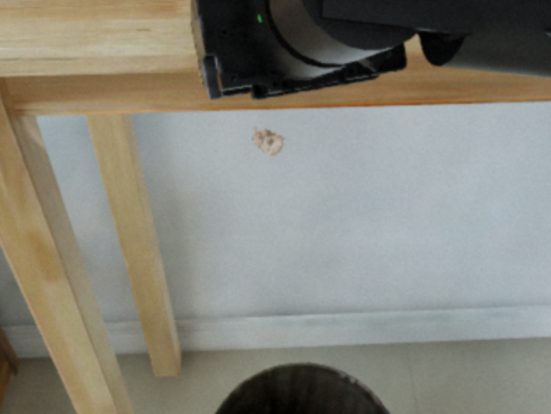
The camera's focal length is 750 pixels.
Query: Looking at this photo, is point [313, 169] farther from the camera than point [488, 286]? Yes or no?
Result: No
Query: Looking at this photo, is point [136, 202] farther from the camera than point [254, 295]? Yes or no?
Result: No
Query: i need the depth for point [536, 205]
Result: ~1.22 m
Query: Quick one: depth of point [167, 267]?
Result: ~1.31 m
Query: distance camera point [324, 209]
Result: ~1.21 m
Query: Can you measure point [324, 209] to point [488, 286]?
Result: ~0.39 m
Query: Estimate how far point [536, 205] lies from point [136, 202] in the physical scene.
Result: ~0.64 m
